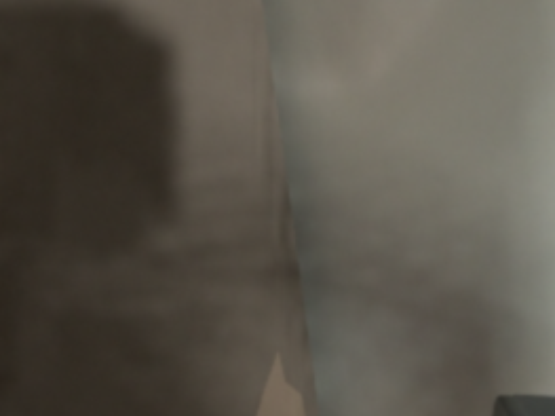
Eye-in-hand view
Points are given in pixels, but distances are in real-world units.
For the log: distance between point x=254, y=288 and point x=77, y=250?
=> 3 cm
Estimate how far from the lens point x=254, y=288 is.
=> 25 cm
From the camera's point of view, is point x=235, y=131 more than 50 cm away?
=> no
please estimate depth for point x=20, y=271
=> 25 cm
What's the distance between point x=273, y=224 and point x=20, y=271?
=> 4 cm
depth of point x=273, y=224
=> 25 cm
In the actual world, point x=275, y=326 is how far from point x=235, y=131?
=> 3 cm
Need depth of point x=275, y=326 from the camera.
=> 25 cm
